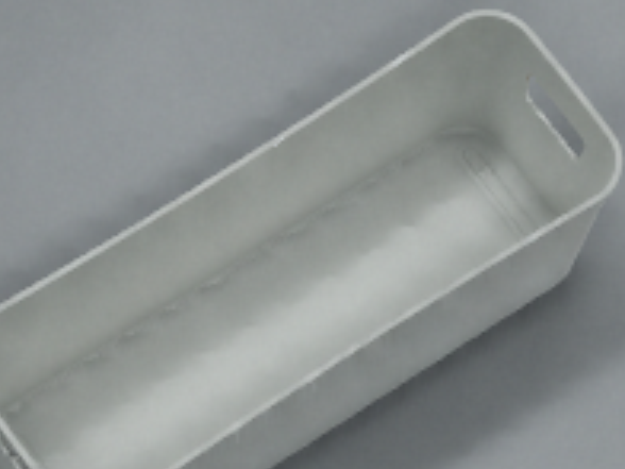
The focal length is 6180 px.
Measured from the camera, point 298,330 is 8.3ft away.
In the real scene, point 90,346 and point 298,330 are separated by 0.3ft, point to point.
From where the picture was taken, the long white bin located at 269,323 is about 8.3ft away.
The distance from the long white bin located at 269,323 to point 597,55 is 0.6ft.
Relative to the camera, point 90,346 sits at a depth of 8.2ft.
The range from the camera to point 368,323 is 8.3ft.
